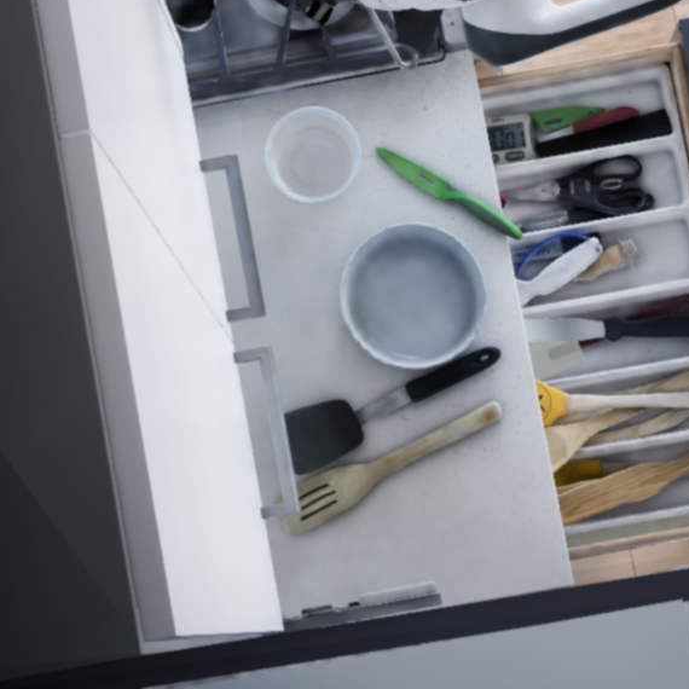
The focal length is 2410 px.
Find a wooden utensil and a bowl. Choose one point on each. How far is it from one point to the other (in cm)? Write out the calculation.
Wooden utensil: at (334, 494), depth ≈ 292.7 cm
Bowl: at (428, 299), depth ≈ 295.5 cm
Offset across the image ≈ 26.4 cm
Depth offset = 295.5 - 292.7 = 2.8 cm
Straight-line distance = √(offset across the image² + depth offset²) = √(26.4² + 2.8²) = 26.5 cm
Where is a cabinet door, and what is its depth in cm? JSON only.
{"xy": [221, 533], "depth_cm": 183.7}
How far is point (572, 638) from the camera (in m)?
1.350
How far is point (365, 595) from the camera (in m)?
2.635
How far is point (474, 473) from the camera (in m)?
2.932
